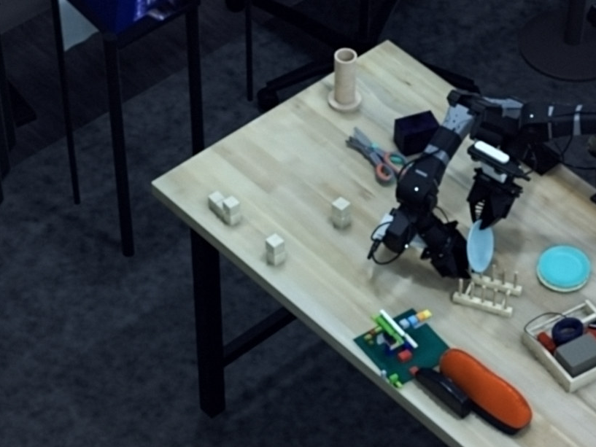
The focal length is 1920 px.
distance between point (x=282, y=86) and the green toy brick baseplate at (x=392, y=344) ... 1.9 meters
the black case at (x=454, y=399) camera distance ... 4.0 meters
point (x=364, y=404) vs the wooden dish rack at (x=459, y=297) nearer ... The wooden dish rack at (x=459, y=297)
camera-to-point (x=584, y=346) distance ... 4.0 meters
